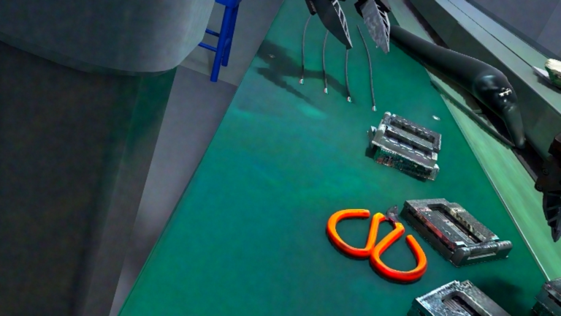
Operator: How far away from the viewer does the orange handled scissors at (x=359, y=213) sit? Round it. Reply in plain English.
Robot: That's 0.48 m.
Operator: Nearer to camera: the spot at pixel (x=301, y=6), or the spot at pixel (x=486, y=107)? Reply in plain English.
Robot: The spot at pixel (x=486, y=107) is nearer the lens.
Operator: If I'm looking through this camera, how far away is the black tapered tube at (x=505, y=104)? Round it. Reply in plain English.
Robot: Somewhere near 0.91 m.
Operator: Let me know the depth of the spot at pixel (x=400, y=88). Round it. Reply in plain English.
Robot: About 0.94 m from the camera.
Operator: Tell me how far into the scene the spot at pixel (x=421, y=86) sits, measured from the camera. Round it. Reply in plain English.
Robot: About 1.00 m.
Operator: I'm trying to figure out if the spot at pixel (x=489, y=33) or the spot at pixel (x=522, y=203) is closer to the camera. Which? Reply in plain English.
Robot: The spot at pixel (x=522, y=203) is closer.
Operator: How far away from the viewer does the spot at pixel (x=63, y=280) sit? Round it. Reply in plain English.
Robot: About 0.35 m from the camera.
